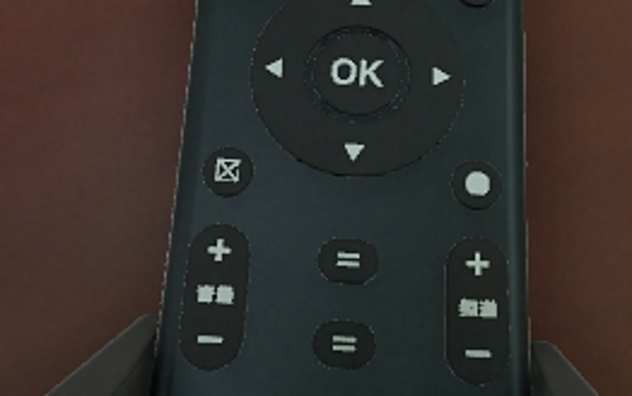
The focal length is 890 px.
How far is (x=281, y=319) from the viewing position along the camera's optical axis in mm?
100

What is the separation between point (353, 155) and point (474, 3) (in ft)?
0.083

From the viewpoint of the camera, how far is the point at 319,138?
0.342 feet

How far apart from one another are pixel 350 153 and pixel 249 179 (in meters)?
0.012

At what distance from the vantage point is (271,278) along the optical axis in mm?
101

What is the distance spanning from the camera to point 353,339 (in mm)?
98

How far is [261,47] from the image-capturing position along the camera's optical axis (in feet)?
0.352

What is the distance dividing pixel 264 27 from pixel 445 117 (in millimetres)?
25

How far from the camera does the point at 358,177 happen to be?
0.104m

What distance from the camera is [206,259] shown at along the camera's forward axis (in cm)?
10.1

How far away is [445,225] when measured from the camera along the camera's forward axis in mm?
102

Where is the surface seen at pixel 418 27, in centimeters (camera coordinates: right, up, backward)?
(1.3, 2.1, -10.8)

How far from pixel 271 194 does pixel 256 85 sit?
13mm

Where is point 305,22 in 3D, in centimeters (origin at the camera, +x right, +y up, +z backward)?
(-0.1, 2.2, -10.8)

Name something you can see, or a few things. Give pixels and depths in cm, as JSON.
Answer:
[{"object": "black remote control", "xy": [401, 276], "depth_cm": 10.1}]
